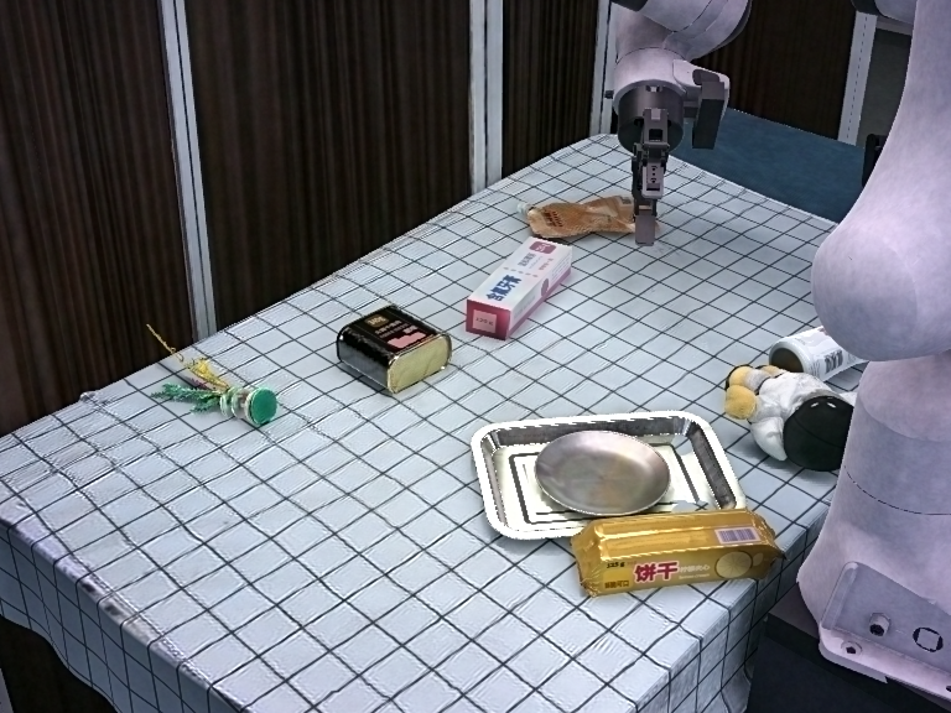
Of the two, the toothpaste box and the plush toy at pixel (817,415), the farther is the toothpaste box.
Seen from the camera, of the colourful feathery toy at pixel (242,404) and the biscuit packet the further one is the colourful feathery toy.
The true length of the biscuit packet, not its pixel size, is 0.6 ft.
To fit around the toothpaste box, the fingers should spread 0.2 ft.
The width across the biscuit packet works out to 0.2 ft.
